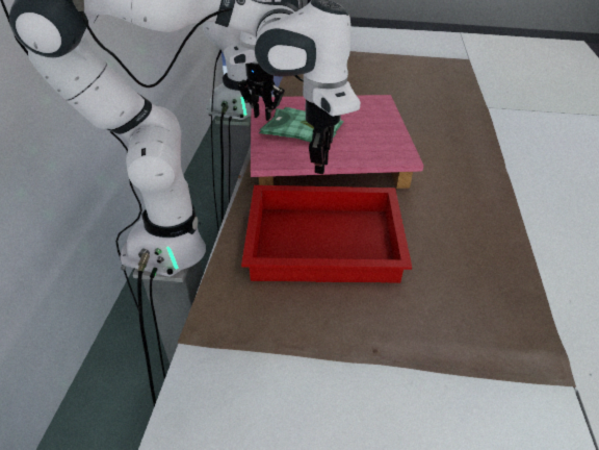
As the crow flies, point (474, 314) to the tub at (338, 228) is 15.7 in.
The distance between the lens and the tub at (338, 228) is 48.2 in.
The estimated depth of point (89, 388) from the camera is 67.1 in.
